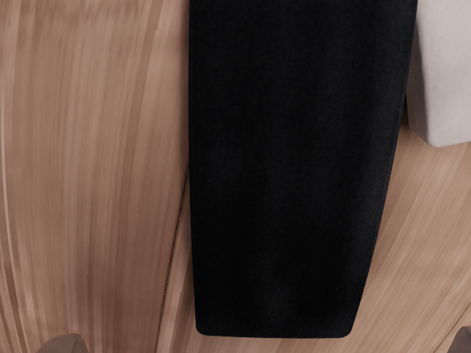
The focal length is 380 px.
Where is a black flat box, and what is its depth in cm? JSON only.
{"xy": [260, 31], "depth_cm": 8.9}
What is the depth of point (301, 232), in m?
0.117
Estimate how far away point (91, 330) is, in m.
0.178
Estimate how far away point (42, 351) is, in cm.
6.9
